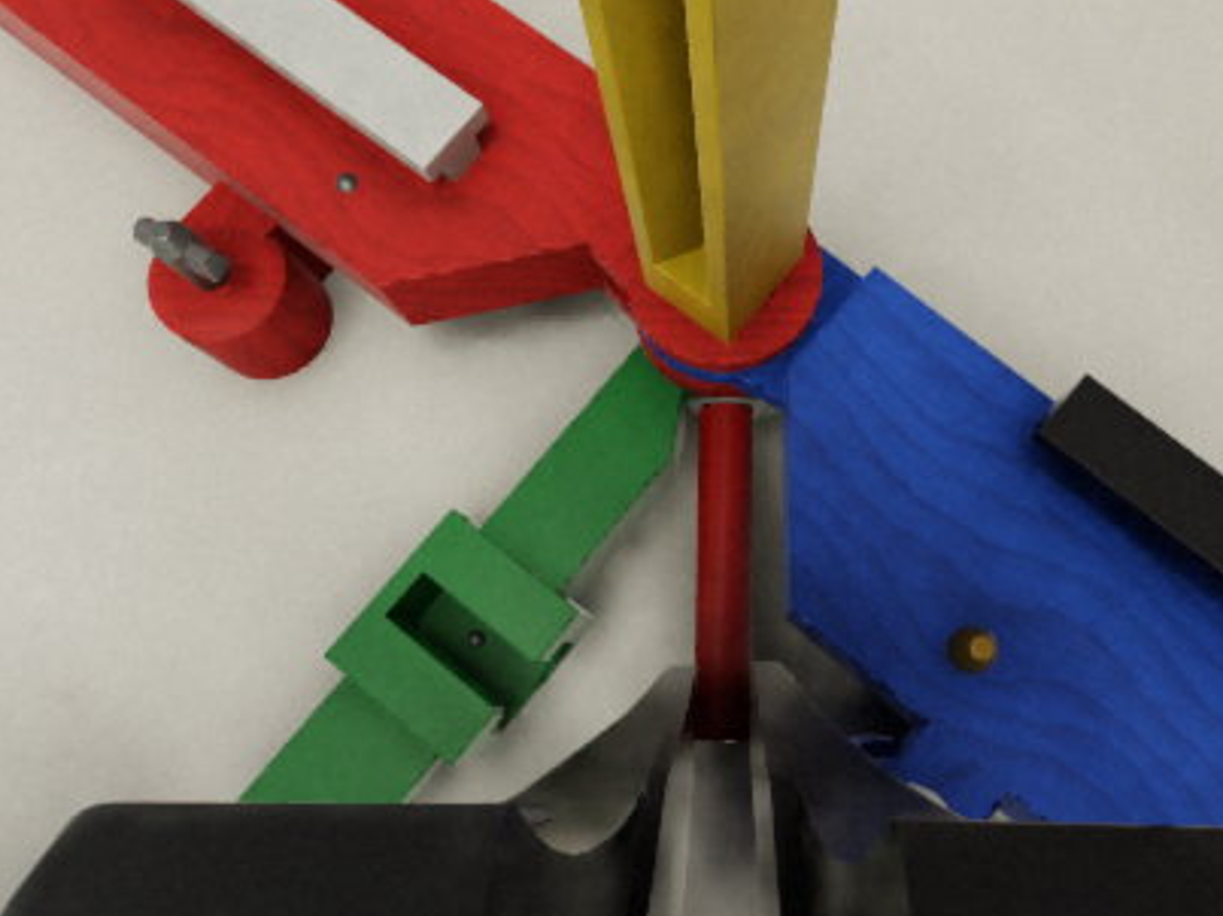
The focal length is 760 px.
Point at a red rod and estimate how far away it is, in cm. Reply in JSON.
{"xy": [717, 662], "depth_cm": 14.5}
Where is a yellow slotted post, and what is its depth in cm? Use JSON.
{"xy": [675, 13], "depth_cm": 8.3}
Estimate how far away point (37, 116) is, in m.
0.180
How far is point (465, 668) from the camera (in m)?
0.154
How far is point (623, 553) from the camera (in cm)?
16.2
